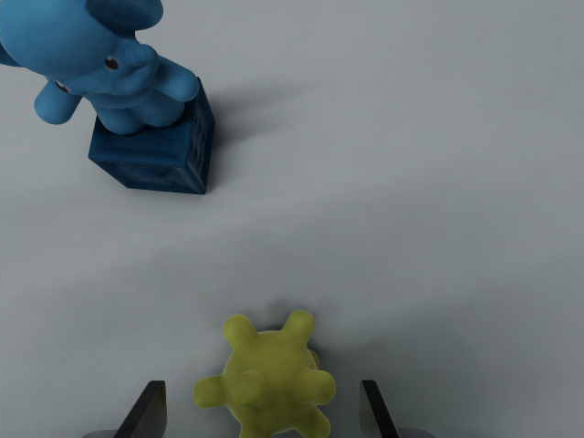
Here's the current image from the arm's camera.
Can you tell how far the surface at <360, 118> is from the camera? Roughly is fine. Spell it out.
twenty-seven centimetres
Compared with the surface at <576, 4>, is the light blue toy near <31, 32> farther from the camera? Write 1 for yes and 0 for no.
0
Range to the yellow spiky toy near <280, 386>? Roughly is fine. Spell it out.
eighteen centimetres
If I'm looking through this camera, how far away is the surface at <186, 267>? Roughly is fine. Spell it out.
twenty-five centimetres
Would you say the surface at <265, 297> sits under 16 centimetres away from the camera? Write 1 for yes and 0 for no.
0
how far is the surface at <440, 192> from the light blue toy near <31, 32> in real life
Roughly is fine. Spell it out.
twenty-three centimetres
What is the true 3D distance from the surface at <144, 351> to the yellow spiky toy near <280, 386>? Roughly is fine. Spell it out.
ten centimetres
